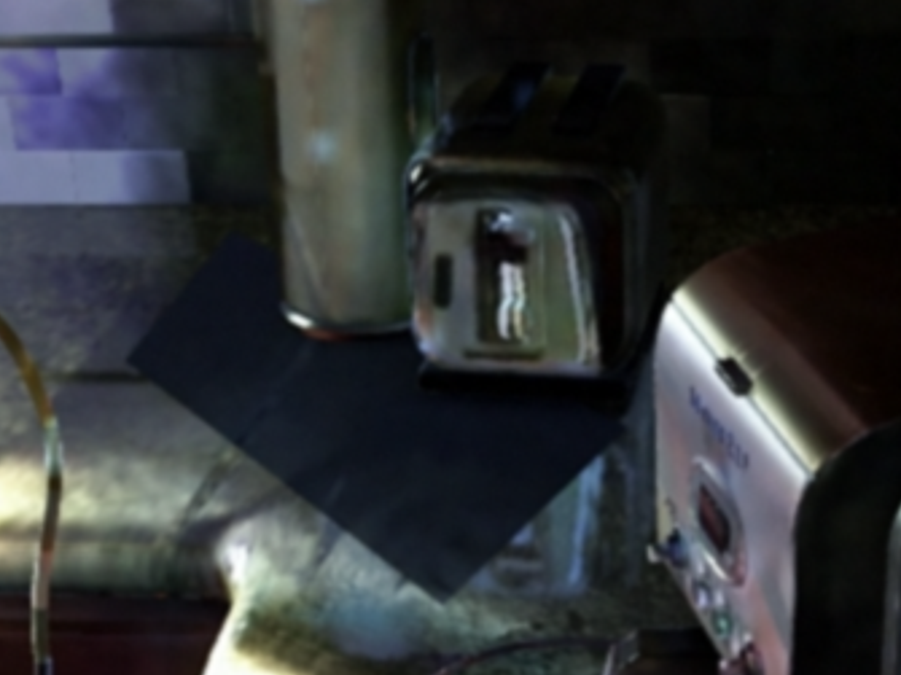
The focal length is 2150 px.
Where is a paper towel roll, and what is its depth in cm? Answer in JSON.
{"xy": [324, 211], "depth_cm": 156.8}
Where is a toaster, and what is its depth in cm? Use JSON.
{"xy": [568, 310], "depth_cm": 145.7}
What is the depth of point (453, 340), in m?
1.484
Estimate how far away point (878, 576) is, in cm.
71.4
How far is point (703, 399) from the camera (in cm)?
77.5
